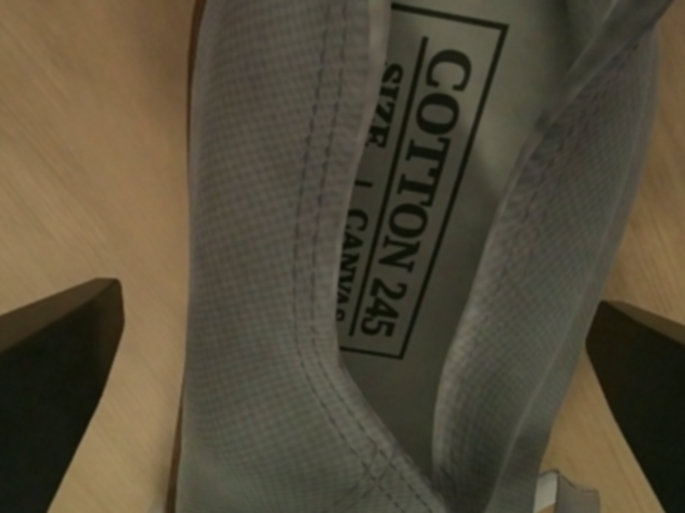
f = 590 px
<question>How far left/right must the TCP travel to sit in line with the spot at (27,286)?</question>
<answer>76 mm to the left, approximately.</answer>
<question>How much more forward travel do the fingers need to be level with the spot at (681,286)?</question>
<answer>About 25 mm, forward only.</answer>
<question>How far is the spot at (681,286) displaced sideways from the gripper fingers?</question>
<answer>For the spot at (681,286): 76 mm to the right.</answer>
